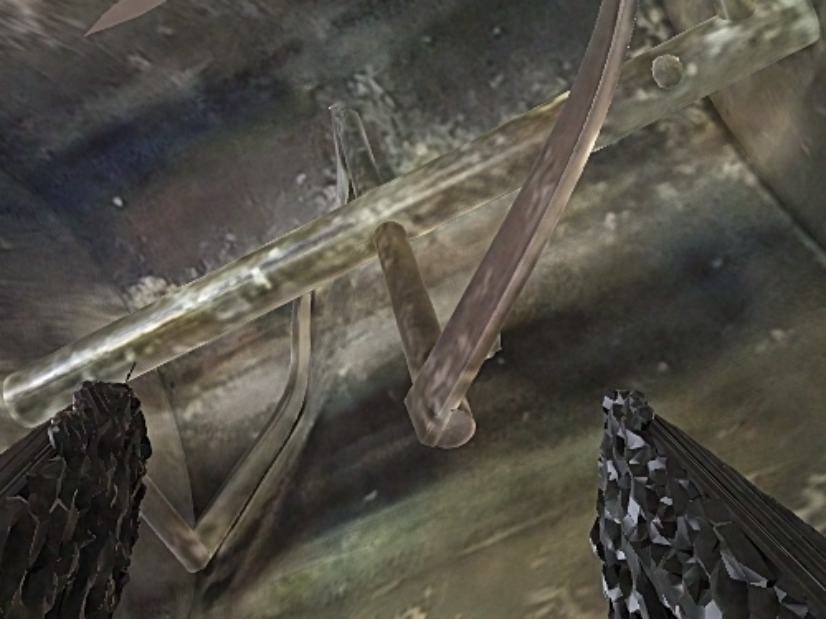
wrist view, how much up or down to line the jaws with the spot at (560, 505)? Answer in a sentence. The end-effector-frame vertical offset from the gripper line to the spot at (560, 505) comes out to 0.281 metres down.
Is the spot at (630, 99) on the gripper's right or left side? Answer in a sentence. To center on the spot at (630, 99), the arm must translate right.
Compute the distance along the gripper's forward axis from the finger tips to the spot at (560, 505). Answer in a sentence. The approach depth from the fingertips to the spot at (560, 505) is about 0.233 metres.
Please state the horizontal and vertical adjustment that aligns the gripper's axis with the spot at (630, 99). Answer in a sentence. In the gripper's own frame, pointing the fingers straight at the spot at (630, 99) calls for a shift of 0.126 metres right and 0.073 metres down.
